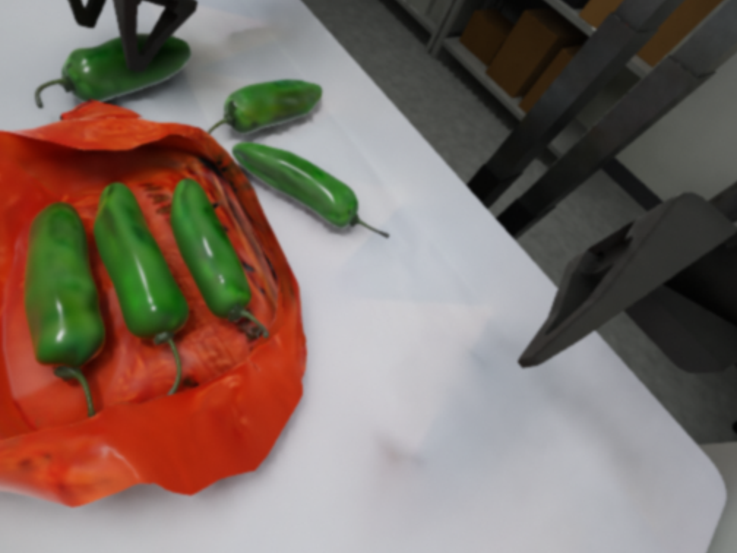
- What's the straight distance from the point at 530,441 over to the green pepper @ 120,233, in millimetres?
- ~347 millimeters.
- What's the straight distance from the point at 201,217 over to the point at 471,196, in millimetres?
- ~311 millimeters.
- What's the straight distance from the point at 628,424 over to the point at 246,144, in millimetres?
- ~431 millimeters.
